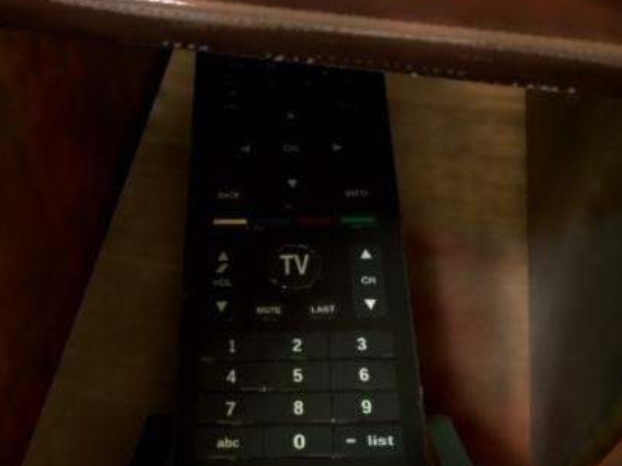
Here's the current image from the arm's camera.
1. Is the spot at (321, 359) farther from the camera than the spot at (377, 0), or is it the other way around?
The spot at (321, 359)
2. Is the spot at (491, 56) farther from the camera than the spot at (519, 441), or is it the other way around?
The spot at (519, 441)
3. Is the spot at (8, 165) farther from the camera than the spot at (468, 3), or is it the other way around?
The spot at (8, 165)
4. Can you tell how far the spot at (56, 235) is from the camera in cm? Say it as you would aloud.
Nineteen centimetres
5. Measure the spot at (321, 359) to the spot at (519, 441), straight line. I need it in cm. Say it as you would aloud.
Six centimetres
